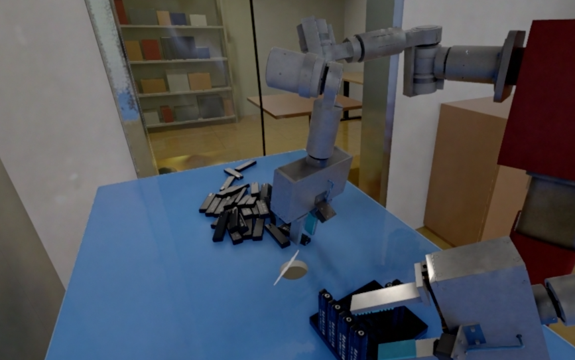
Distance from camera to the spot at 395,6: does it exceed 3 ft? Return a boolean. True
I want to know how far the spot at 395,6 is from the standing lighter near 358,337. 5.0 ft.
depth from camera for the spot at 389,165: 5.8 ft.
